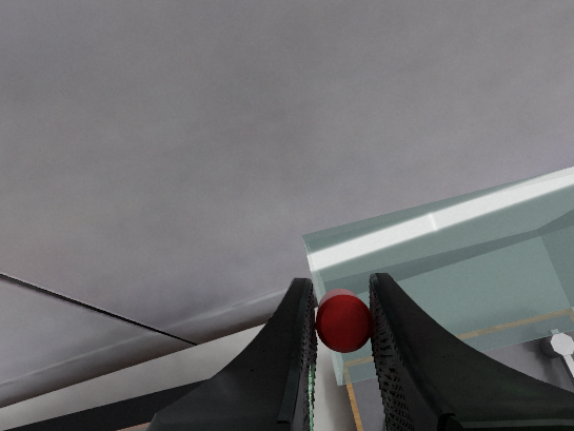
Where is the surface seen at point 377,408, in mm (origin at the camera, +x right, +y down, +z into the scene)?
(62, 132, 252)

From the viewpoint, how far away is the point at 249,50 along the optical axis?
0.117 meters

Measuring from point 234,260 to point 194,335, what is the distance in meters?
0.163

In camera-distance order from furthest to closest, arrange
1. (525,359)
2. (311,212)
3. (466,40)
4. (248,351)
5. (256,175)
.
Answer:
(525,359)
(311,212)
(256,175)
(466,40)
(248,351)

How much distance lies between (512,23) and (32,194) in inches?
7.34

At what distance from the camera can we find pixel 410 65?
14.1 centimetres

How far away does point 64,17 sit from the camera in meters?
0.096

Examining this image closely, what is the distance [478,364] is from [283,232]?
16.9 cm

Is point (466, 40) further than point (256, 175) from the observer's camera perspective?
No

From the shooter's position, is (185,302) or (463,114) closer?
(463,114)

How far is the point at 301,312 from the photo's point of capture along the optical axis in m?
0.093

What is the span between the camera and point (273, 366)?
0.072 meters

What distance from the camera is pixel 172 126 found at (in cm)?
13.5

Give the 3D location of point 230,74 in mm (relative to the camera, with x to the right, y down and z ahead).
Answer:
(-18, -45, 123)

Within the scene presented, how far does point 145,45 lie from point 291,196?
0.344 feet

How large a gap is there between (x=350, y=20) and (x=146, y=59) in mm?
61

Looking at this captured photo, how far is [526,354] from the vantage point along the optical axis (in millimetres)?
250

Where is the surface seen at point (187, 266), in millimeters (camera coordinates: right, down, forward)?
(-60, 31, 234)

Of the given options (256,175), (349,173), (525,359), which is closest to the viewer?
(256,175)

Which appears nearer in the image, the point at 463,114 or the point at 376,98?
the point at 376,98

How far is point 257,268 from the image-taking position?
10.55 inches

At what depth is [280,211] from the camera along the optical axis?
20.7 cm

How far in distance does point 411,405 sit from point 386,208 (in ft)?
0.605
